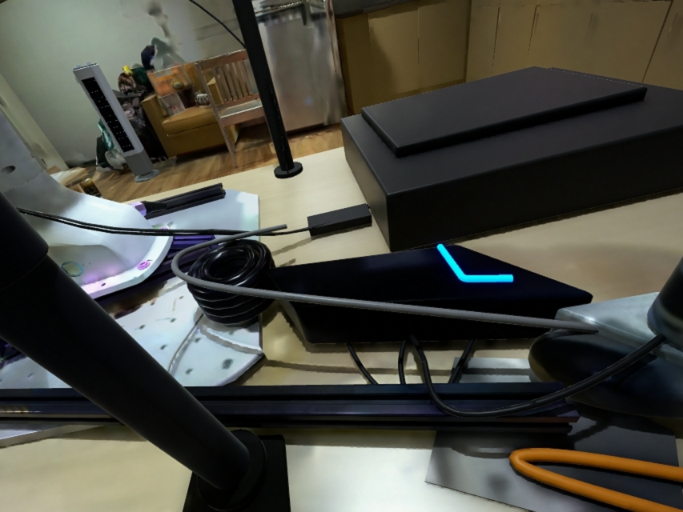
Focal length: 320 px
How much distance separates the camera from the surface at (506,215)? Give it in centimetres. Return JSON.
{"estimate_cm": 42}
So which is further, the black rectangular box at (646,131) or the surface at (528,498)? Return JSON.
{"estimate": "black rectangular box at (646,131)"}
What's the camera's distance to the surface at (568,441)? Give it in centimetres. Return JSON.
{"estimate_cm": 24}
